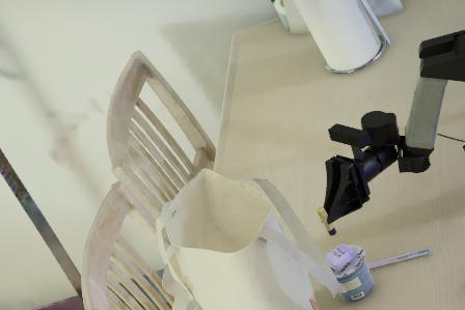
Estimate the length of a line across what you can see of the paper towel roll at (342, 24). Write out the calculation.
Actual size ≈ 14.8 cm
Endpoints: (314, 40), (371, 9)
Size in pixels = sqrt((371 - 314)^2 + (40 - 9)^2) = 65 px
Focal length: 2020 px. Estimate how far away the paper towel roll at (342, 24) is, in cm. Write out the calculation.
Distance from the camera = focal length * actual size / size in pixels = 2020 * 14.8 / 65 = 459.9 cm
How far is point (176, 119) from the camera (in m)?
5.09
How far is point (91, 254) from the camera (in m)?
4.43
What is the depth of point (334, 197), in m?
4.05
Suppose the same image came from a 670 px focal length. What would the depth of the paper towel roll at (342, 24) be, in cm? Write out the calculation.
Distance from the camera = focal length * actual size / size in pixels = 670 * 14.8 / 65 = 152.6 cm
